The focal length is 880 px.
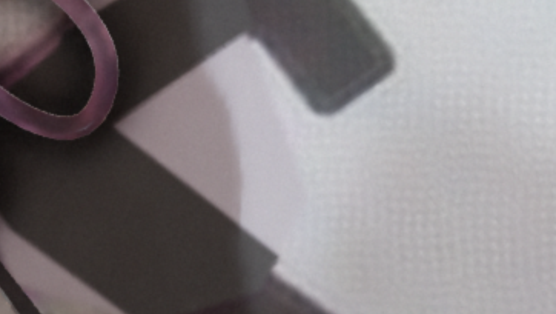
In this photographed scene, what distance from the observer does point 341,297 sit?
182 millimetres

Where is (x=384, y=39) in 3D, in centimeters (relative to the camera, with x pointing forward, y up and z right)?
(19.4, 2.6, 2.3)

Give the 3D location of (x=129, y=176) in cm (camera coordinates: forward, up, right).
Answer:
(18.2, -0.4, -3.1)

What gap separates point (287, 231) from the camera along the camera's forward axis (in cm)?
18.4

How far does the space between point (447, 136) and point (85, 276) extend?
8.2 centimetres

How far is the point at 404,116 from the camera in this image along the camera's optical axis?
0.626 feet

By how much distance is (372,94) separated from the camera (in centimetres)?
19.1

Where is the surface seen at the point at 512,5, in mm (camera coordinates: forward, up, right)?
(197, 33, 51)

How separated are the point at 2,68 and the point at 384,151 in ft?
0.27

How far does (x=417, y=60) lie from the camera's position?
0.634 feet

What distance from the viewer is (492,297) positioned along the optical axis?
0.18m

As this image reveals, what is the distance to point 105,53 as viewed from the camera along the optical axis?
17.8 cm

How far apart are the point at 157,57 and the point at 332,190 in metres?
0.05

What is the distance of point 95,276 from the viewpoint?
0.583 feet

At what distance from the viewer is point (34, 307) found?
0.598ft
